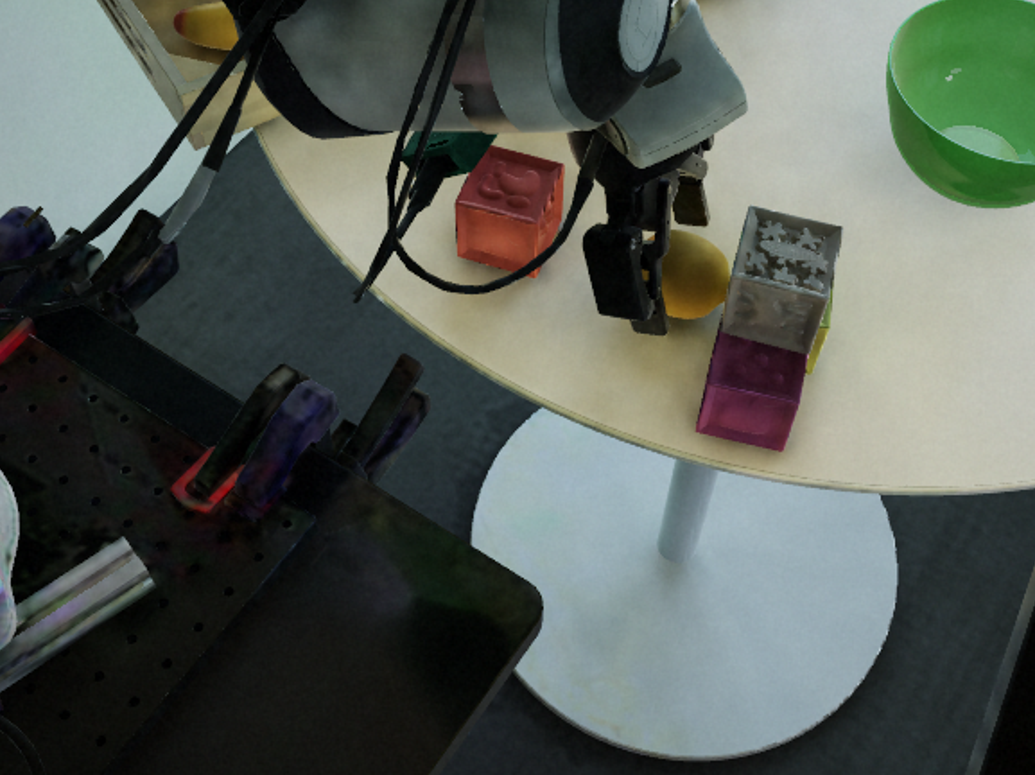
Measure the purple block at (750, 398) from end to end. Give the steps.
Real size ≈ 6.3 cm
Edge pixels: (739, 443), (764, 344)
Size in the image = √((764 - 739)² + (443 - 344)²) = 102 px
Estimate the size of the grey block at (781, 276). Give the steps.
Real size ≈ 7.6 cm
Edge pixels: (765, 344), (797, 215)
Size in the image = √((797 - 765)² + (344 - 215)²) = 133 px
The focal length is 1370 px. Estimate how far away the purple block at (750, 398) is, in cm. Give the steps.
Depth = focal length · real size / size in the image = 1370 · 6.3 / 102 = 84.6 cm
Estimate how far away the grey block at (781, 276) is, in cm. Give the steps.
Depth = focal length · real size / size in the image = 1370 · 7.6 / 133 = 78.3 cm
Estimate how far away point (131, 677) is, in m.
0.744
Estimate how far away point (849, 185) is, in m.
0.937
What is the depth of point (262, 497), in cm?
79.5
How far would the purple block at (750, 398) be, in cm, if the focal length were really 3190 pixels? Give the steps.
Depth = focal length · real size / size in the image = 3190 · 6.3 / 102 = 197.0 cm
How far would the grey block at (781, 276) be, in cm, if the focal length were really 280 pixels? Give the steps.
Depth = focal length · real size / size in the image = 280 · 7.6 / 133 = 16.0 cm
